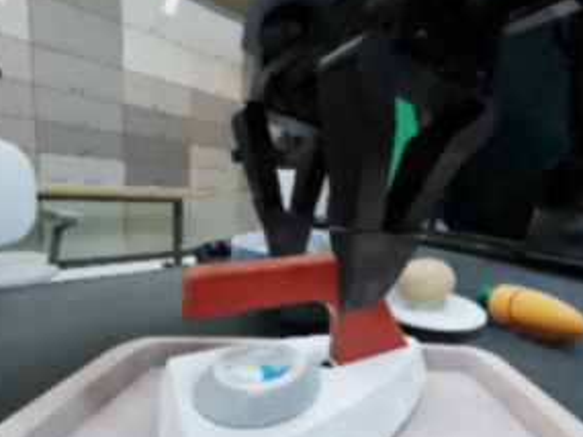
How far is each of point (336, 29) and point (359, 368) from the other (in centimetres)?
12.9

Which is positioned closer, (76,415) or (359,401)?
(359,401)

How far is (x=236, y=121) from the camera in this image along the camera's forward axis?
0.155 meters

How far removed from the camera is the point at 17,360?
7.79 inches

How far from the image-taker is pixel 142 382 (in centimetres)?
16.9

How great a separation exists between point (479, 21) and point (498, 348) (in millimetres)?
213

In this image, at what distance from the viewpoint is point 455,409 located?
0.445ft

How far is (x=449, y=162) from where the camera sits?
0.087 meters

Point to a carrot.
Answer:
(571, 325)

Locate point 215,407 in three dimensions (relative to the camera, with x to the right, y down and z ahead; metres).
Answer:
(-0.021, 0.062, 0.105)

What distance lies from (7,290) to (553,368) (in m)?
0.421

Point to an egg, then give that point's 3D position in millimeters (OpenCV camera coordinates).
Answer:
(418, 290), at (116, 64, 252)

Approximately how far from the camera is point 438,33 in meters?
0.073

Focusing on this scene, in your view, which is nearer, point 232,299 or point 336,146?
point 336,146

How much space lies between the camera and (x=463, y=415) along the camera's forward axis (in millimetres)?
131

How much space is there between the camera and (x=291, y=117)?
15.1cm

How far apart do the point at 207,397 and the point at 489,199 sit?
774 mm

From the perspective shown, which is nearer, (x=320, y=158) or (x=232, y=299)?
(x=232, y=299)

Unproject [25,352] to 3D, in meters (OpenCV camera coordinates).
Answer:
(-0.142, 0.078, 0.207)
